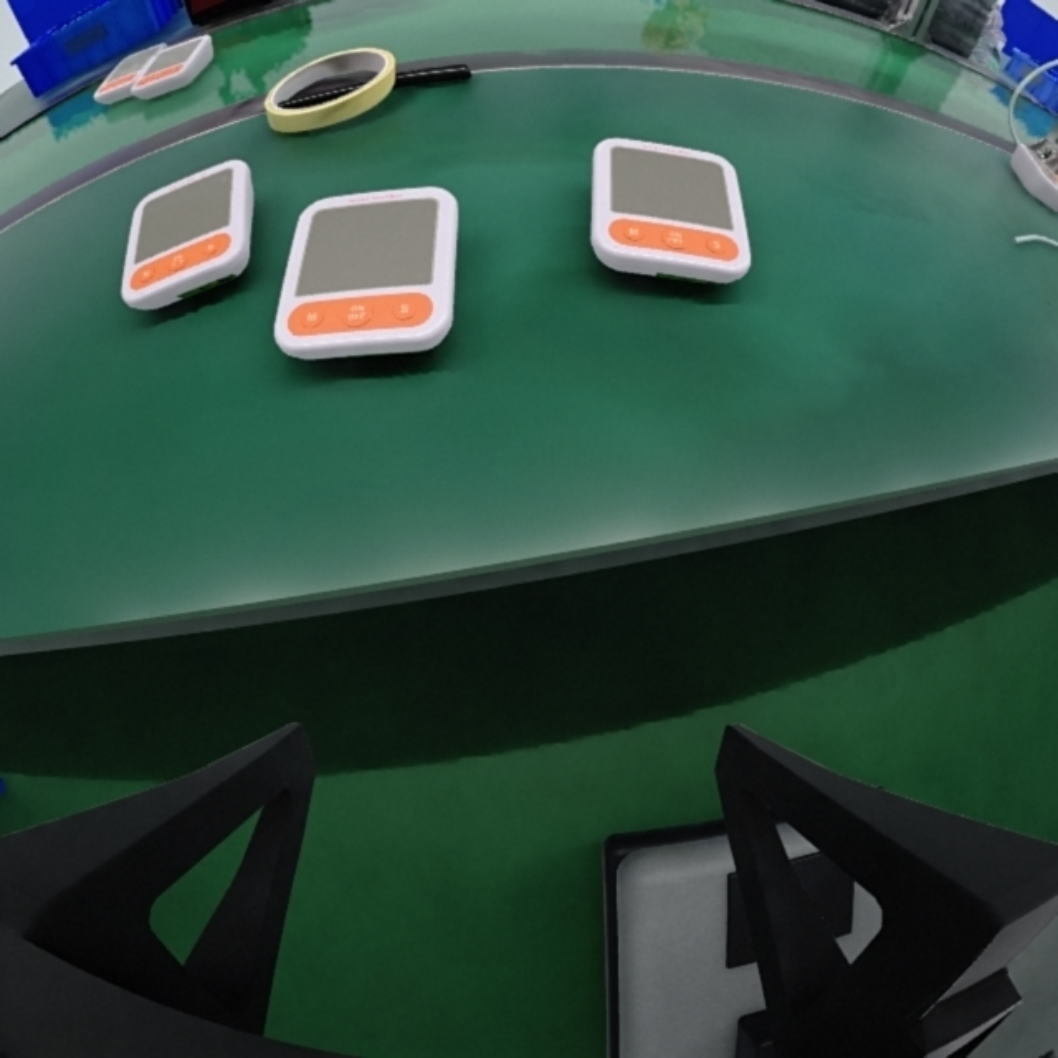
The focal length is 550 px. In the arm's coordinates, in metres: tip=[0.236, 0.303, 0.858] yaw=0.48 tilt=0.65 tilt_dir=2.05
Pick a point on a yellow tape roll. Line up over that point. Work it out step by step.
Yellow tape roll: pixel (333, 114)
Going straight down, the gripper lands at: (516, 709)
Gap right in the picture ≈ -0.114 m
Gap up in the picture ≈ 0.330 m
Picture right, in the arm's axes = (cos(yaw), sin(yaw)) = (cos(0.48), sin(0.48)) = (0.887, 0.462)
Picture up, in the arm's axes = (-sin(yaw), cos(yaw)) = (-0.462, 0.887)
Move = gap right * picture right + gap up * picture up = -0.114 * (0.887, 0.462) + 0.330 * (-0.462, 0.887) = (-0.254, 0.240) m
Goal = tip + move = (0.236, 0.303) + (-0.254, 0.240) = (-0.018, 0.543) m
Length of the move = sqrt((-0.254)^2 + 0.240^2) = 0.349 m
Lined up already (within 0.02 m)? 0.349 >= 0.02, so no
